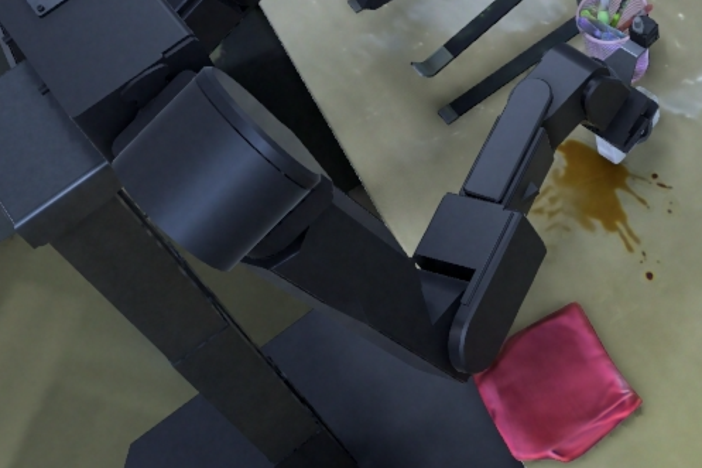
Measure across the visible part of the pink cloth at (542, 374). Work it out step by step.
True size ≈ 16.6 cm
Opposite edges: (515, 332), (590, 448)
Size in the image = √((590 - 515)² + (448 - 332)²) = 138 px
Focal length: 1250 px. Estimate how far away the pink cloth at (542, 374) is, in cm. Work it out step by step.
Depth = focal length × true size / size in the image = 1250 × 16.6 / 138 = 150.4 cm
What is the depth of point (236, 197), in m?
0.913
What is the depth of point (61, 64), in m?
0.955
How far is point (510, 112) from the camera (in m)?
1.308
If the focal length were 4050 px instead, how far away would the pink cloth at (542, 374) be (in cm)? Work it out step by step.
Depth = focal length × true size / size in the image = 4050 × 16.6 / 138 = 487.2 cm
